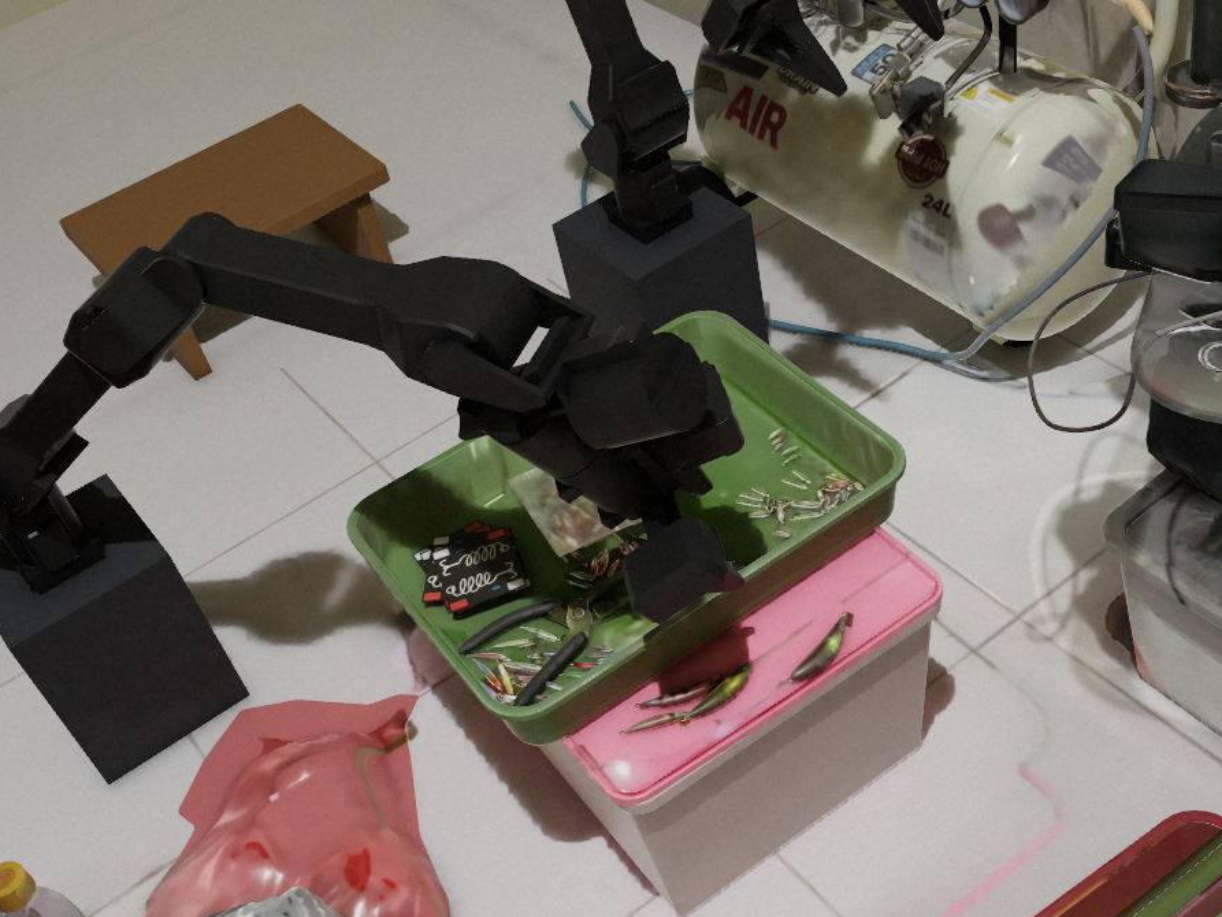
* **the black card at (463, 570) width (real):** 6 centimetres
* **the black card at (463, 570) depth value:** 112 centimetres
